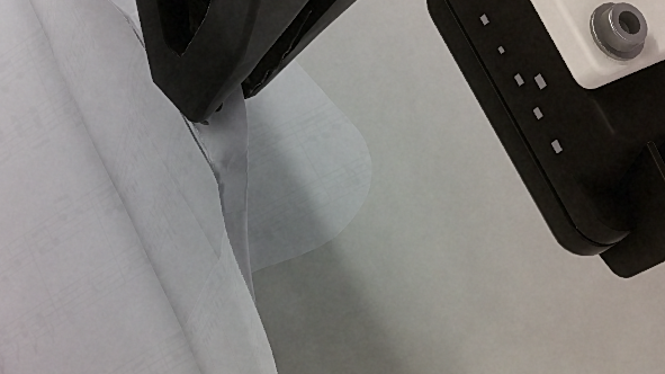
[request] Of the spot at pixel (x=278, y=19) and the spot at pixel (x=664, y=62), which one is farther from the camera?
[reply] spot at pixel (x=278, y=19)
[request] what's the real distance the spot at pixel (x=664, y=62) to the spot at pixel (x=176, y=328)
[mm] Number only.
[reply] 227
[request] So how far away from us is the spot at pixel (x=297, y=329) in this picture (mm)? Number only.
[reply] 564
[request] Depth of the spot at pixel (x=176, y=328) from the viewer (mm)? Number only.
[reply] 531
[request] Order the spot at pixel (x=573, y=174) and the spot at pixel (x=291, y=29) by distance to the camera: which is closest?
[reply] spot at pixel (x=573, y=174)
[request] From where this photo was taken, how far away is the spot at pixel (x=475, y=180) (mm)? Number only.
[reply] 573
